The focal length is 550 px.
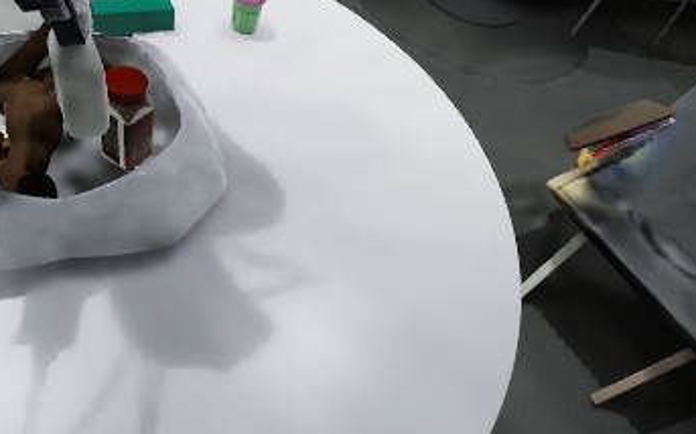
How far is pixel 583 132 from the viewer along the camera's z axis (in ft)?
4.66

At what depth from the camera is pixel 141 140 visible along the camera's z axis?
59.3cm

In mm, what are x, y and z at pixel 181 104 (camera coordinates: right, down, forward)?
(-191, -118, 613)

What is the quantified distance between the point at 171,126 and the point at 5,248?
250mm

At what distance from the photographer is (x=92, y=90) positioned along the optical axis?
0.46 metres

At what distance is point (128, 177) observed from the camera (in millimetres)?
511

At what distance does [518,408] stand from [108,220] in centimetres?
126.2

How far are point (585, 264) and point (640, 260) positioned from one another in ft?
1.47

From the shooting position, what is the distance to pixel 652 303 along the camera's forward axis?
1.40 metres

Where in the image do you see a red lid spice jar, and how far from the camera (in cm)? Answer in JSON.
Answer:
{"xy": [136, 128], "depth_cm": 57.3}

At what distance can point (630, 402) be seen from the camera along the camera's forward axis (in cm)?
157.9

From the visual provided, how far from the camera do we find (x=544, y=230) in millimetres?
1903

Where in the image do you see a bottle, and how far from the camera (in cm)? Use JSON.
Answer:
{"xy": [78, 92], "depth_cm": 45.0}

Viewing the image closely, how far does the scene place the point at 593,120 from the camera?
4.807 feet

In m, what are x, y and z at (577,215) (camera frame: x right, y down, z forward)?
(0.551, 0.017, 1.470)
